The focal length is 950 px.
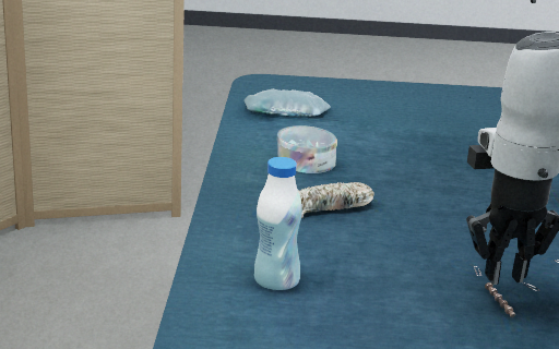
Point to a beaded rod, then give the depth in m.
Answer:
(491, 290), 1.356 m

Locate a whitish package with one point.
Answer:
(307, 99)

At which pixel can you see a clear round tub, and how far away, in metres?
(325,161), 1.710 metres

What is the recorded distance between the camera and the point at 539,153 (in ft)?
3.940

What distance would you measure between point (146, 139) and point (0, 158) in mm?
445

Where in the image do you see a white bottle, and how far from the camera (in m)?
(270, 215), 1.290 m

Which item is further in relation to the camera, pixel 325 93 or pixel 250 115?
pixel 325 93

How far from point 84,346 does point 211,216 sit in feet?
3.486

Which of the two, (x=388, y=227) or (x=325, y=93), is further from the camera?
(x=325, y=93)

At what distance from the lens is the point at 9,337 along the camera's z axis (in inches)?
97.14

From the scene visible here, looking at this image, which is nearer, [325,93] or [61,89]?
[325,93]

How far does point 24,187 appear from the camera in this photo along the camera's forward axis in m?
2.951

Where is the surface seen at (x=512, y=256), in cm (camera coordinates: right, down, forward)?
(35.9, 12.7, 147.1)

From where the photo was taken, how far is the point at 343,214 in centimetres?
157.1

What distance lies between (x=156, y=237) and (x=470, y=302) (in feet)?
5.846

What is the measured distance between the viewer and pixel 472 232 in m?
1.288

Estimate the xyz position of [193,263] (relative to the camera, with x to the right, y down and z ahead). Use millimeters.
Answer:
(-126, 130, 1398)

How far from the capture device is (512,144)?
120.9cm

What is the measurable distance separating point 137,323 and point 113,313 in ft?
0.270

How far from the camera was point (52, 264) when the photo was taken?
2.813m

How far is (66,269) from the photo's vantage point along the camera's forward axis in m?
2.789
